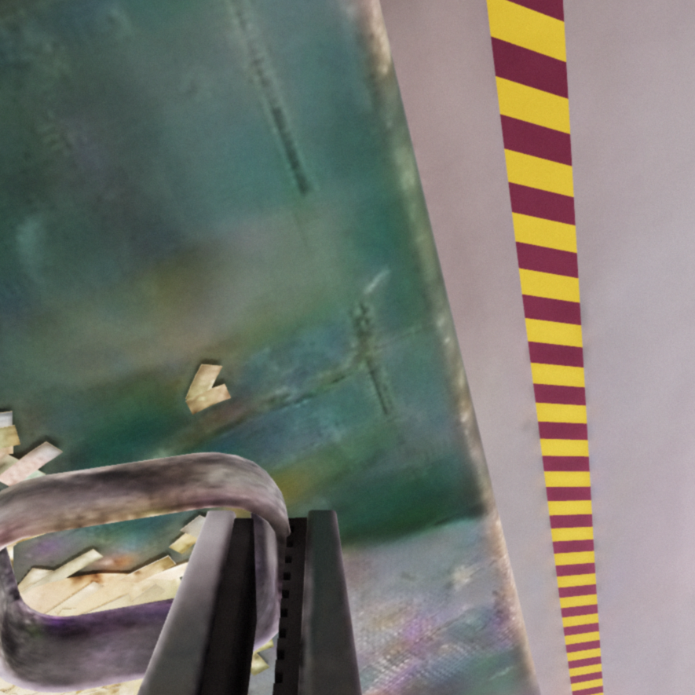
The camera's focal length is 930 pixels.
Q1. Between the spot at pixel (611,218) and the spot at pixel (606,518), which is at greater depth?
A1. the spot at pixel (606,518)

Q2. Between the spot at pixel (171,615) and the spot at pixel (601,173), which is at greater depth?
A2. the spot at pixel (601,173)

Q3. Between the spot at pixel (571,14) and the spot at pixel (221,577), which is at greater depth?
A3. the spot at pixel (571,14)

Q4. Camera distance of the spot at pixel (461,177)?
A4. 1.21 m

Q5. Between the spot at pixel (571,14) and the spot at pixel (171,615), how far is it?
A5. 1.11 m

